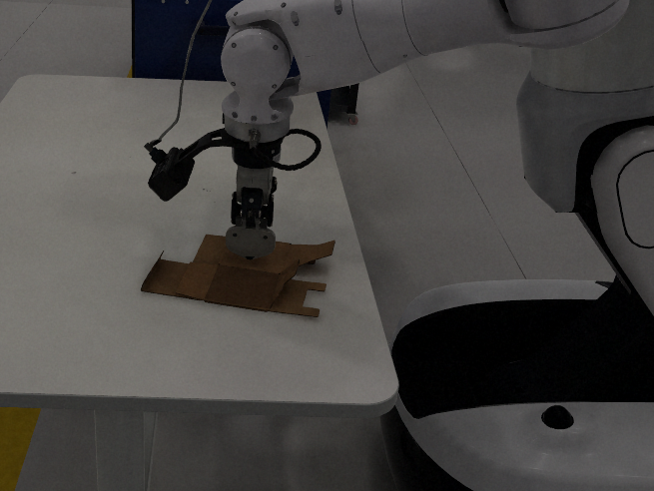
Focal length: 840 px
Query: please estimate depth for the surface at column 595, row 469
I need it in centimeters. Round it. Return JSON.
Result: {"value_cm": 136}
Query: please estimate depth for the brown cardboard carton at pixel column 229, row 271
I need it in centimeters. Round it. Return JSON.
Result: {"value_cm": 102}
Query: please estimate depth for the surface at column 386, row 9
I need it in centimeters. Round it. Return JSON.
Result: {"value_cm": 79}
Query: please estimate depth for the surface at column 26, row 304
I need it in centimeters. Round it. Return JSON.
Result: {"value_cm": 92}
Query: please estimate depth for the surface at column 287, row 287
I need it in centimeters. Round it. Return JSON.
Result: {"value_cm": 101}
